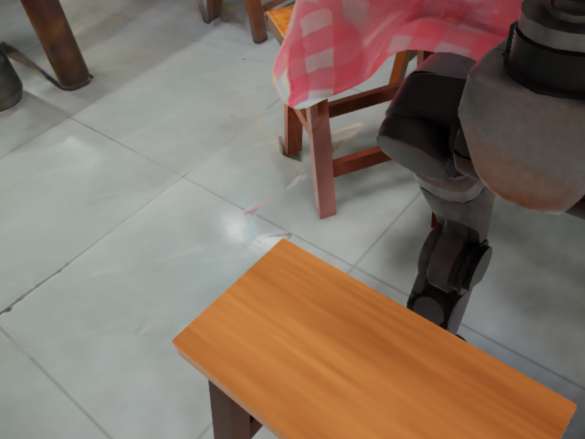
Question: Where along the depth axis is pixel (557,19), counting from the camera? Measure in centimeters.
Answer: approximately 36.7 cm

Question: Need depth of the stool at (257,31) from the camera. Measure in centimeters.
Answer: approximately 202.1 cm

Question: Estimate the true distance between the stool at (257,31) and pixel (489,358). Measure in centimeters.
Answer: approximately 170.9 cm

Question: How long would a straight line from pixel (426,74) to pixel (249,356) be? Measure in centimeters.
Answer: approximately 35.5 cm

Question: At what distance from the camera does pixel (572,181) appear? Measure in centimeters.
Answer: approximately 39.4 cm

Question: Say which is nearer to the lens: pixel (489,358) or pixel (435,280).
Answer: pixel (489,358)

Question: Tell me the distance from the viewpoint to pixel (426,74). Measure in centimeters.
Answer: approximately 50.7 cm

